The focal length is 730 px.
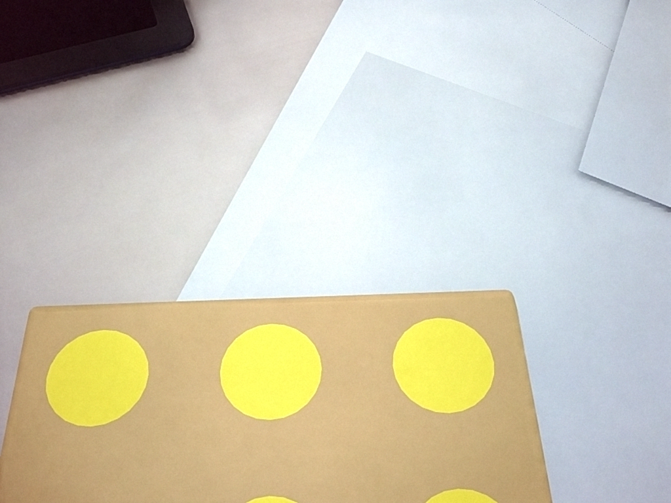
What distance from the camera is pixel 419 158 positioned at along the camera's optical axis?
242 mm

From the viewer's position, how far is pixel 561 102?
25.4 centimetres

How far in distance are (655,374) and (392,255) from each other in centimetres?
8.2

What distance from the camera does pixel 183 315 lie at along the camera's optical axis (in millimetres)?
84

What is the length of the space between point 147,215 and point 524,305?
4.75 inches

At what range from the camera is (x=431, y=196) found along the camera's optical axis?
9.21 inches

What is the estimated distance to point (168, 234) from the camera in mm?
229

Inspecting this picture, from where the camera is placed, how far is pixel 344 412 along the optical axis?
0.078m

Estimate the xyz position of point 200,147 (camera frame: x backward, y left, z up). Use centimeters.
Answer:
(-24.6, 4.6, 3.5)

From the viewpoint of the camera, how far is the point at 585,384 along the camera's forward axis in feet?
0.662

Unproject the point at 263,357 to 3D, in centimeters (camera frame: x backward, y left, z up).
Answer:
(-8.1, 0.8, -1.2)

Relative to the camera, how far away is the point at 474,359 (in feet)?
0.264

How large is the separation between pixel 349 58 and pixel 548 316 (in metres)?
0.119

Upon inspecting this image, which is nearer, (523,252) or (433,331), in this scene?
(433,331)

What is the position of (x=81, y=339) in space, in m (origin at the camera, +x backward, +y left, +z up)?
(-0.082, 0.029, -0.010)

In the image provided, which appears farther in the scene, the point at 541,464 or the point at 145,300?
the point at 145,300

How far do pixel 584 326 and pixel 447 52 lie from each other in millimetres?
114

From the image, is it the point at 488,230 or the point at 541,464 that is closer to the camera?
the point at 541,464

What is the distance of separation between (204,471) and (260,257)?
150mm

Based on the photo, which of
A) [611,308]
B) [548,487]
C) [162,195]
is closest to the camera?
[548,487]

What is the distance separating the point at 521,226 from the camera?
0.748ft

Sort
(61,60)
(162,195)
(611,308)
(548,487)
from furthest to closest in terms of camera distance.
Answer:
(61,60)
(162,195)
(611,308)
(548,487)

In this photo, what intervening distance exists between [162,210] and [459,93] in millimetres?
110
